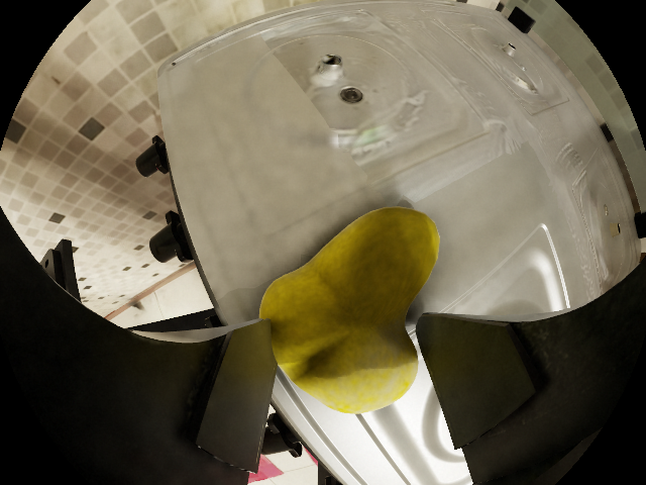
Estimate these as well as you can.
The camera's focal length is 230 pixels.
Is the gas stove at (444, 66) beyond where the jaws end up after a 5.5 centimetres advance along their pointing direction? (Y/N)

Y

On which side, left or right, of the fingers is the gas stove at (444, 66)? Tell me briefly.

Right, that's it.

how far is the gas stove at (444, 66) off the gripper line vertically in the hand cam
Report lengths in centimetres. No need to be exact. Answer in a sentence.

It's 14 centimetres up.

